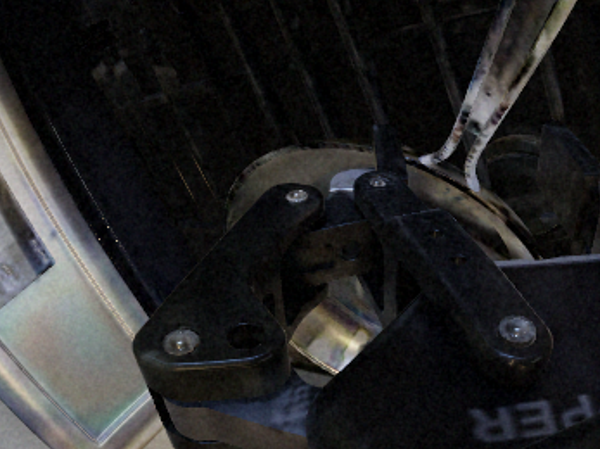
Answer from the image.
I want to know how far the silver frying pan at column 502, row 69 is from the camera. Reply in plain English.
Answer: Close to 0.192 m.
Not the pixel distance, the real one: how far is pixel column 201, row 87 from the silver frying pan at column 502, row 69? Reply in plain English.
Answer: I'd say 0.277 m.
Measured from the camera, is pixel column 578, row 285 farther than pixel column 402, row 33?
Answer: no
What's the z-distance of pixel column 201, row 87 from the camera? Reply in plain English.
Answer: Close to 0.411 m.
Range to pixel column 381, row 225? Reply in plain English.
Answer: Approximately 0.103 m.
